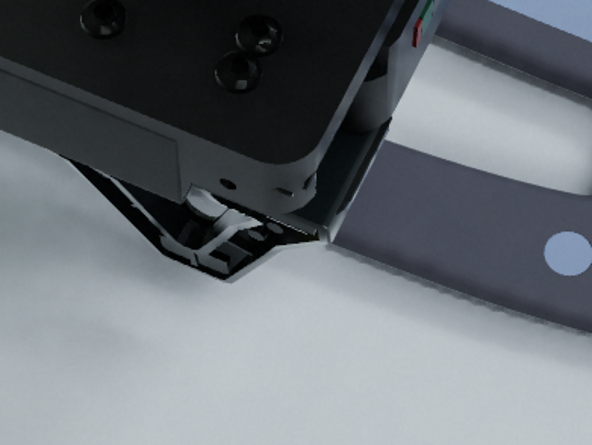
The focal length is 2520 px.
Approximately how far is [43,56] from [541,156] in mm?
146

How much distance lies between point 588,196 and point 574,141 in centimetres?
1.7

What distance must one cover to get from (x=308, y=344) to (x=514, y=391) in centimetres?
3.6

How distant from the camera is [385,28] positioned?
323mm

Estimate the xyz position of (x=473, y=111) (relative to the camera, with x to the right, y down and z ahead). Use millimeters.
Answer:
(31, -20, 446)

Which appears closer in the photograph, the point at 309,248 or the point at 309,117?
the point at 309,117

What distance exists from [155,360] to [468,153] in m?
0.067

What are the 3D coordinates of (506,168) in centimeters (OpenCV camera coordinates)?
(3.7, -0.9, 44.1)

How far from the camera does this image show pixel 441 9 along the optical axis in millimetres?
347

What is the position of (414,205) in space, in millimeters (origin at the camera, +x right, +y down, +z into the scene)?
(20, -3, 429)

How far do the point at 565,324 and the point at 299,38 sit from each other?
122mm

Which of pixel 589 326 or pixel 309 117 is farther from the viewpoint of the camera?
pixel 589 326

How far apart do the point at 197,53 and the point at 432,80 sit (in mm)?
137

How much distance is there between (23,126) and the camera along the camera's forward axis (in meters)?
0.330

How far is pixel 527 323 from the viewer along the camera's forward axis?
42.8 centimetres

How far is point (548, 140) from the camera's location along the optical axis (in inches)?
17.48

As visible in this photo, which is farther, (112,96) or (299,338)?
(299,338)

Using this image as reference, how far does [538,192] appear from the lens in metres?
0.430

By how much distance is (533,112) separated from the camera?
17.57 inches

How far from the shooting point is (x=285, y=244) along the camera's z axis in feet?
1.224

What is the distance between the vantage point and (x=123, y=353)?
1.395 ft
